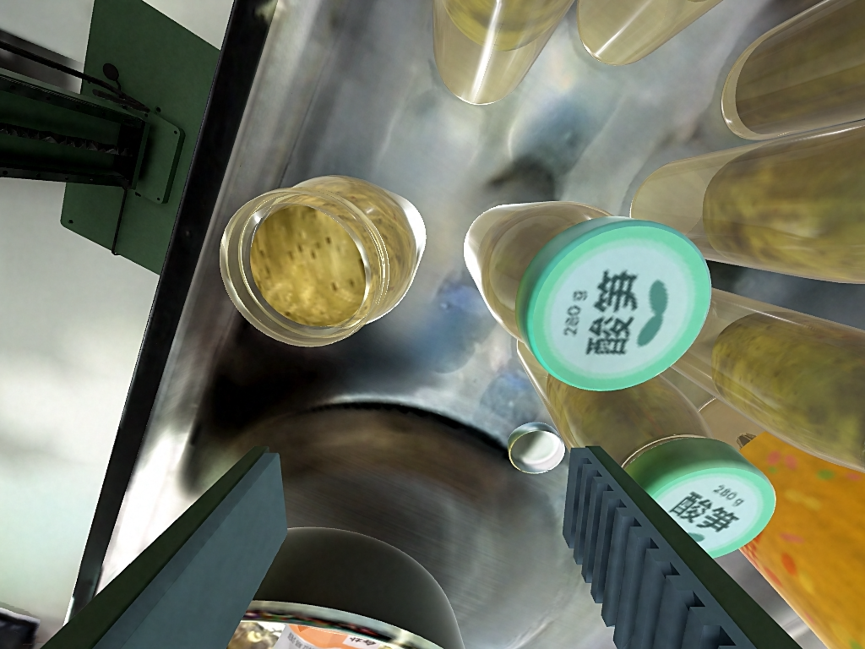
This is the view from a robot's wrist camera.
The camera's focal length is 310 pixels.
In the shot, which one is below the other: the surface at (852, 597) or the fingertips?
the surface at (852, 597)

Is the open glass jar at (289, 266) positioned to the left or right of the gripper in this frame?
left

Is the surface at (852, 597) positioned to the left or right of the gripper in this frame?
right

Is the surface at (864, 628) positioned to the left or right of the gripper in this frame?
right

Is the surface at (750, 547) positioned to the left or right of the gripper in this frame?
right

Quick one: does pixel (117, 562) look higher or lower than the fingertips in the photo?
lower

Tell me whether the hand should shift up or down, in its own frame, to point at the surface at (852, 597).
down

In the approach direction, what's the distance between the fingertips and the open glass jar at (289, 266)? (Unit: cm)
3.0 cm

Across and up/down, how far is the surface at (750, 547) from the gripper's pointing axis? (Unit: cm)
right: 23.0 cm / down: 14.6 cm

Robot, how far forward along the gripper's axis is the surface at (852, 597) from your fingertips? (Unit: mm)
67 mm

